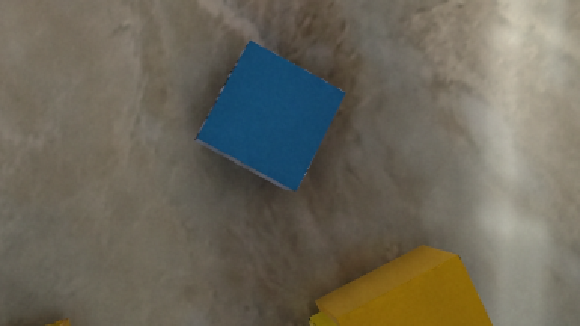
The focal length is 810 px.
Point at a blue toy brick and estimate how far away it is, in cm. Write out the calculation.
Pixel: (283, 133)
Edges: (244, 167), (298, 66)
Size in pixels = √((298 - 244)² + (167 - 66)²) = 115 px
Physical size ≈ 3.3 cm
Distance = focal length × physical size / size in pixels = 810 × 3.3 / 115 = 23.2 cm
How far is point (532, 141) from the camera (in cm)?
26.6
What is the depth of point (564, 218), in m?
0.263
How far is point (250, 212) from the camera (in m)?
0.251
